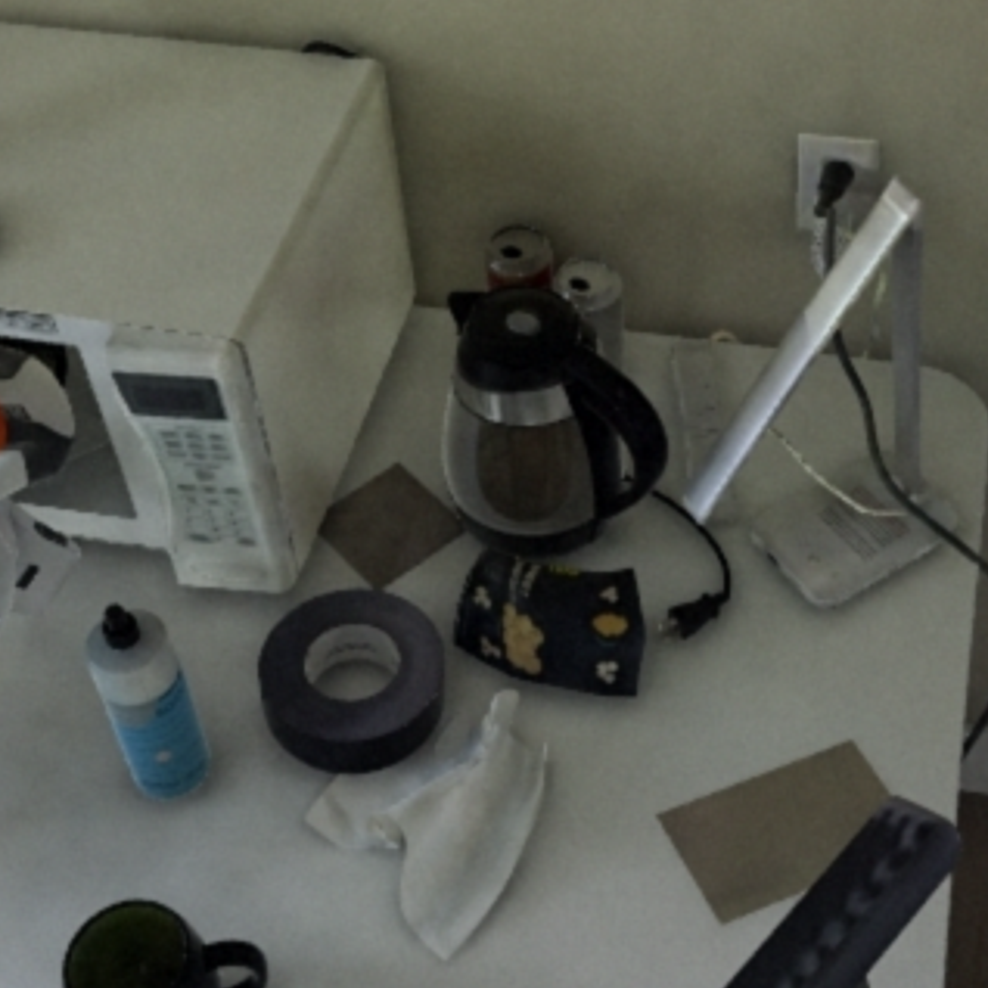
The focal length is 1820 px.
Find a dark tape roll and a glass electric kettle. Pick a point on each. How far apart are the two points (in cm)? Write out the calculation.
Dark tape roll: at (405, 713), depth ≈ 144.7 cm
Glass electric kettle: at (526, 476), depth ≈ 153.6 cm
Difference across the image ≈ 20.3 cm
Depth difference = 153.6 − 144.7 = 8.9 cm
Straight-line distance = √(difference across the image² + depth difference²) = √(20.3² + 8.9²) = 22.2 cm
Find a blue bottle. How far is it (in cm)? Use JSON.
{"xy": [166, 768], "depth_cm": 142.6}
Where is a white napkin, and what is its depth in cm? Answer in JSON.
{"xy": [455, 862], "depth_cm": 140.4}
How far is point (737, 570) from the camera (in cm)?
159.8
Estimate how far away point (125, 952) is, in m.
1.324
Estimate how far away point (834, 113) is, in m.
1.597
